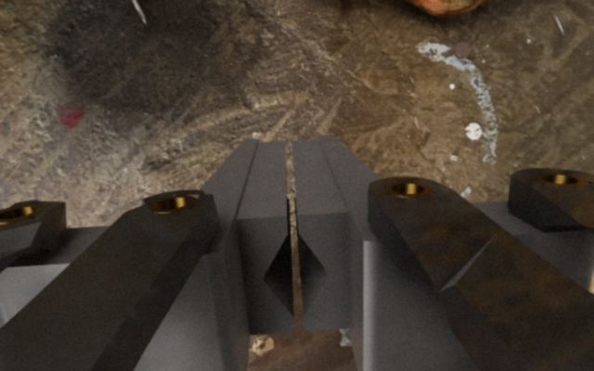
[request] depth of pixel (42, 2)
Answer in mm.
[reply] The depth is 168 mm.
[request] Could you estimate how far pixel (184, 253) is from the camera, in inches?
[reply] Roughly 1.5 in.
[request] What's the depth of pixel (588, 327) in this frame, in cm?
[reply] 2.3 cm from the camera.
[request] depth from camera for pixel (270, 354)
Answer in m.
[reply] The depth is 0.157 m.
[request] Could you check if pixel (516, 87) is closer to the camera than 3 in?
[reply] no
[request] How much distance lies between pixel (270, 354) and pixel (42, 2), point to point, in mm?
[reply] Just about 182 mm.
